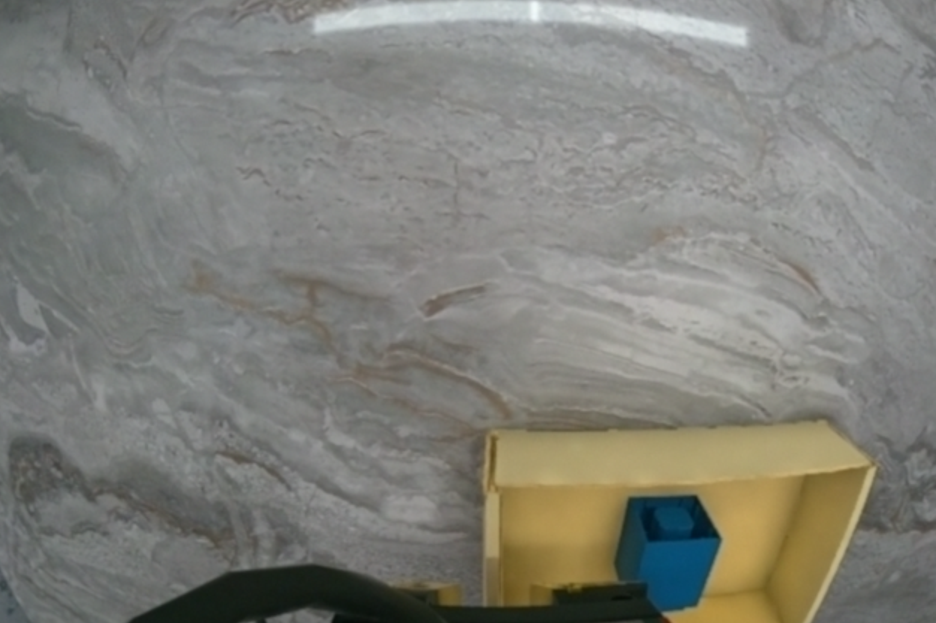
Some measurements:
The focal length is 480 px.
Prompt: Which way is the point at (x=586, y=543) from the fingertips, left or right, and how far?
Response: right: 4.0 centimeters

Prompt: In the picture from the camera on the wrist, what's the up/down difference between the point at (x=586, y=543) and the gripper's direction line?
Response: up: 1.4 centimeters

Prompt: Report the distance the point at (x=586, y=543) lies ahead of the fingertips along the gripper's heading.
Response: 2.8 centimeters

